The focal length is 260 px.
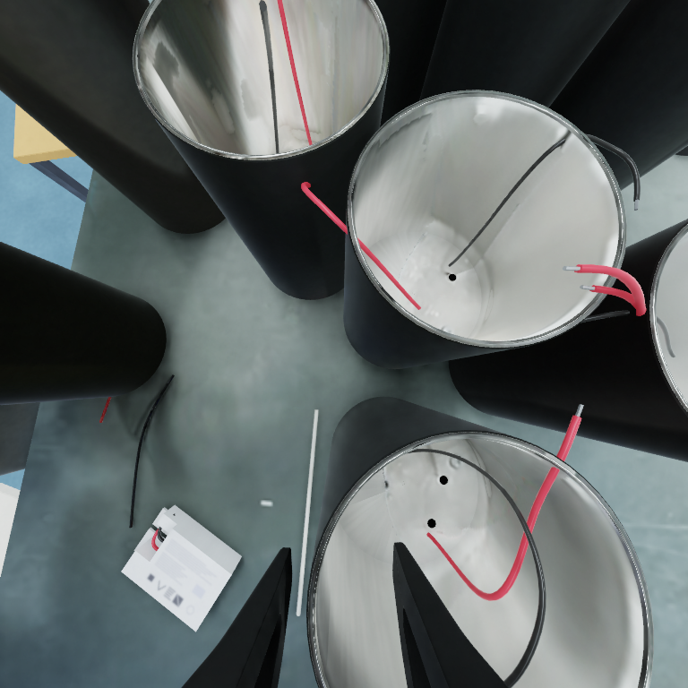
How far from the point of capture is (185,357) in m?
0.23

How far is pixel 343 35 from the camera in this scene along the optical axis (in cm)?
11.6

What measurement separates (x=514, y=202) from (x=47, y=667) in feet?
1.50

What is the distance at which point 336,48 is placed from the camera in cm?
12.3

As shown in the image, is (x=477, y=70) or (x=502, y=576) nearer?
(x=502, y=576)

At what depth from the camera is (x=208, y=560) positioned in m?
0.19

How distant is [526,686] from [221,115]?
0.917 ft

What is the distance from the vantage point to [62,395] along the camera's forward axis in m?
0.17

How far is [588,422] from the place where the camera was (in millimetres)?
116

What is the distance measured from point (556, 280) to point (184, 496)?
0.30m

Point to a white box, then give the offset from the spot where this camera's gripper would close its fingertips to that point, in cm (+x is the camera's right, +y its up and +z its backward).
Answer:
(194, 583), offset (-11.1, -10.6, -10.5)

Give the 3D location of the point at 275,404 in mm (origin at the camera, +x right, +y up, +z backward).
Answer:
(-61, -54, -230)

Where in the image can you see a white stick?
(315, 426)

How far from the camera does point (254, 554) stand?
8.38 inches

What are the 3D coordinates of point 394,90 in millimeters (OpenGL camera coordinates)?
(40, 203, -205)

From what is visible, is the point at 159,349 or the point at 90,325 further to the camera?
the point at 159,349

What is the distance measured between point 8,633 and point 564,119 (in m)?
0.48

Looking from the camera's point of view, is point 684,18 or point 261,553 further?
point 261,553

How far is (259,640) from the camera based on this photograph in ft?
0.18

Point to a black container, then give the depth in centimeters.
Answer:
(465, 245), 16.9 centimeters
